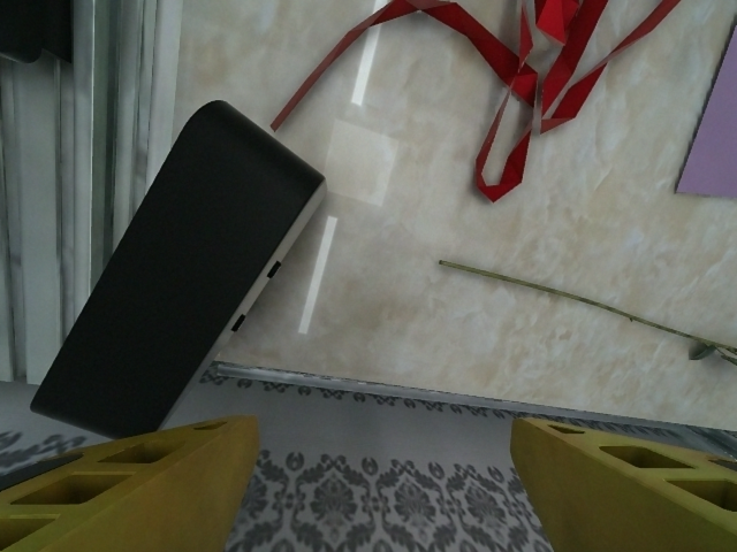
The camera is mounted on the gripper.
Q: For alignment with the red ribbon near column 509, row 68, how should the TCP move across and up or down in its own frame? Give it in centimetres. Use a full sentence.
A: The in-plane displacement between the gripper axis and the red ribbon near column 509, row 68 amounts to 9.2 cm right and 17.4 cm up.
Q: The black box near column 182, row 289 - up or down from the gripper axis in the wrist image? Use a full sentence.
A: To face the black box head-on, the arm should shift in its camera frame up.
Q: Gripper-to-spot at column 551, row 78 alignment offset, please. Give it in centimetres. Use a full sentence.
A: The lateral and vertical move bringing the gripper in line with the spot at column 551, row 78 is 12.0 cm right and 16.6 cm up.
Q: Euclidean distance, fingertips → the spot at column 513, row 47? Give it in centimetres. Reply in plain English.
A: Straight-line range from the fingertips to the spot at column 513, row 47: 25.2 cm.
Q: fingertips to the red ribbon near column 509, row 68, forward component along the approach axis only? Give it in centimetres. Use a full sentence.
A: Depth-wise, along the approach, the red ribbon near column 509, row 68 lies in front of the fingers by 12.5 cm.
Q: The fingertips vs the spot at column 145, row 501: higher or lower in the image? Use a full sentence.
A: In the image, the fingertips appear higher than the spot at column 145, row 501.
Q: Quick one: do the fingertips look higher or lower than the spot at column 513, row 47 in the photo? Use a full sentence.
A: In the photo, the fingertips appear lower than the spot at column 513, row 47.
